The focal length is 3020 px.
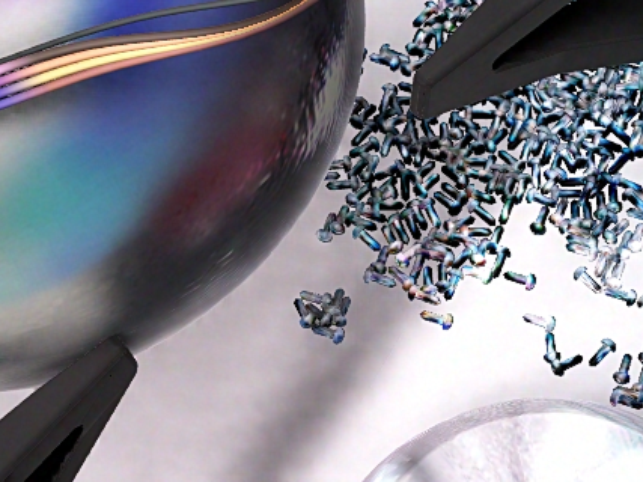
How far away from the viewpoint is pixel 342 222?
706mm

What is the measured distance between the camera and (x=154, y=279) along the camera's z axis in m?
0.504

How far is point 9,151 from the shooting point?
483 mm

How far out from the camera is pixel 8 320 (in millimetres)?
498

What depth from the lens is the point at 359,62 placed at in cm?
53.2

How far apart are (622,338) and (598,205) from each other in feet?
0.109

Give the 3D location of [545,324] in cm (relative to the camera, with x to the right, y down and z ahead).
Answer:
(5.2, 1.9, 69.5)

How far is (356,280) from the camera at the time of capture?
70.2 cm

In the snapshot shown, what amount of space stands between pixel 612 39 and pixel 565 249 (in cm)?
15.2

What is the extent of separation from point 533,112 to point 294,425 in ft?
0.320

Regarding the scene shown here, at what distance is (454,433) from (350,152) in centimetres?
9.6

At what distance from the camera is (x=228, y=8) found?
496mm

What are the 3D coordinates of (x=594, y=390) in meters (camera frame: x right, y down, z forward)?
(0.062, 0.034, 0.690)

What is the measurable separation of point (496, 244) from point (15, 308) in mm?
225

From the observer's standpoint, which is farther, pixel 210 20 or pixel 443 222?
pixel 443 222

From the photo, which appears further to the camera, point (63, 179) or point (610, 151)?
point (610, 151)

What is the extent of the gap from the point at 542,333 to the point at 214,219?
0.206 meters

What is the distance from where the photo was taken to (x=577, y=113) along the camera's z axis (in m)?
0.717

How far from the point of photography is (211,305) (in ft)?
1.727

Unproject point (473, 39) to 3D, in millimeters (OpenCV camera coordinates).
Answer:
(27, -35, 529)

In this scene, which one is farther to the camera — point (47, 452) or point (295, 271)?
point (295, 271)
